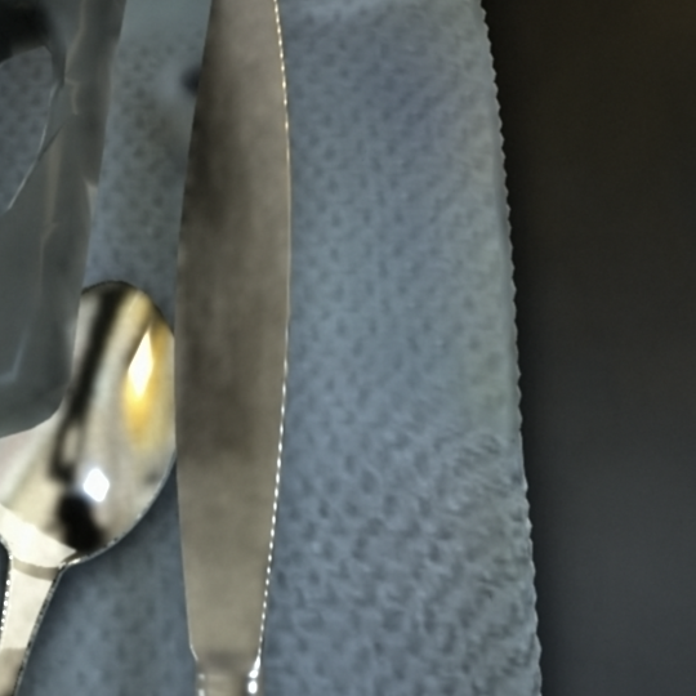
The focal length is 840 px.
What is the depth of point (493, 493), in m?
0.155
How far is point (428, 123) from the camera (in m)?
0.176
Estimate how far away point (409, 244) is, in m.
0.170
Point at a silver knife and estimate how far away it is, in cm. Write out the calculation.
Pixel: (241, 190)
Edges: (175, 416), (284, 419)
Apparent size = sqrt((284 - 175)**2 + (419 - 416)**2) = 109 px
Real size ~ 1.6 cm
Depth = focal length * real size / apparent size = 840 * 1.6 / 109 = 12.3 cm
